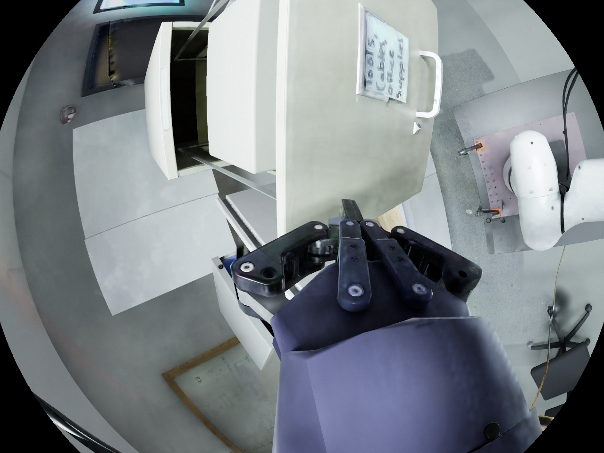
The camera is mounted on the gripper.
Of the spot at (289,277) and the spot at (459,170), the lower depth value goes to the spot at (289,277).
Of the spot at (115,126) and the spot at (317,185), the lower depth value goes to the spot at (317,185).
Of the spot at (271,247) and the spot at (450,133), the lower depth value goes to the spot at (271,247).
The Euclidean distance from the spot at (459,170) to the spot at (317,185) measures 162 centimeters.
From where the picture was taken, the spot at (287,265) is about 11 centimeters away.
